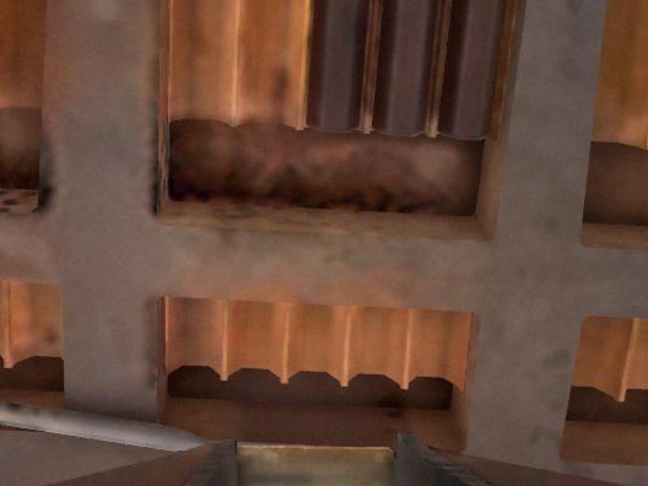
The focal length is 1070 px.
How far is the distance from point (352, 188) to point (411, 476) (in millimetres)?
95

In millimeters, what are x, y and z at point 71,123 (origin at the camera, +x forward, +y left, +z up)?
(210, 50, 24)

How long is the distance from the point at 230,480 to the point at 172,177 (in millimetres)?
99

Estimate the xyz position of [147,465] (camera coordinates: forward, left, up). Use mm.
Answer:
(135, 22, -28)

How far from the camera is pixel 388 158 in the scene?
237mm

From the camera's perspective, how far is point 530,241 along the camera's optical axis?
0.722 feet

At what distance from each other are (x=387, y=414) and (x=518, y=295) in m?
0.046

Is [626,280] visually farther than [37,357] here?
No

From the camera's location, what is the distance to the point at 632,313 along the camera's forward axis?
22.5 cm

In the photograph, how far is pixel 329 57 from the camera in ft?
0.704

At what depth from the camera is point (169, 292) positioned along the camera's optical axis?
0.721ft

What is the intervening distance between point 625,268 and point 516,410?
0.124 feet

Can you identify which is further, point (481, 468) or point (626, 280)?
point (626, 280)

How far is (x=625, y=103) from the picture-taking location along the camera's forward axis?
0.752ft

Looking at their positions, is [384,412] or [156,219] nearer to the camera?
[156,219]

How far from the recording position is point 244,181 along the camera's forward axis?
0.237 metres

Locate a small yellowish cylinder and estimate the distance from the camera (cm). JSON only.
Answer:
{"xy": [320, 464], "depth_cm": 17.7}

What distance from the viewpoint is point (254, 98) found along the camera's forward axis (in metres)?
0.226
